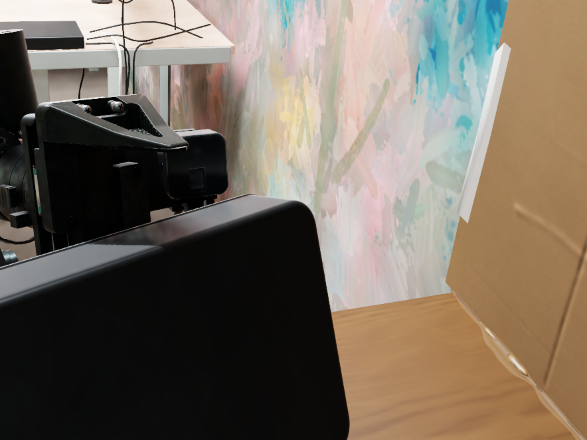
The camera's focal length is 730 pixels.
Prompt: Determine the distance from pixel (243, 40) to pixel (348, 333). Measure in meters. A rough figure will do.
Response: 1.16 m

Prompt: In terms of distance to the camera, which is greater: pixel (243, 40) or pixel (34, 279)?
Response: pixel (243, 40)

Prompt: distance between pixel (34, 279) and pixel (40, 81)? Measure in meters. A rough figure will do.
Response: 1.49 m

Prompt: Tell me how far into the scene pixel (40, 81) sits, measured from the camera. Measure in meters. A rough figure will do.
Response: 1.70 m

Prompt: Roughly how far is pixel (1, 212) from pixel (255, 47) in the actual scene? Measure in meters. A rough figure will do.
Response: 1.35 m

Prompt: Pixel (255, 47): less than 0.9 m from camera?
Response: no

Prompt: Is pixel (1, 212) nearer to the camera than pixel (131, 357), or the other way round?
Response: pixel (131, 357)

Prompt: Tell me the distance between the camera and pixel (348, 333). Measure in meters. A rough figure will do.
Response: 0.87 m

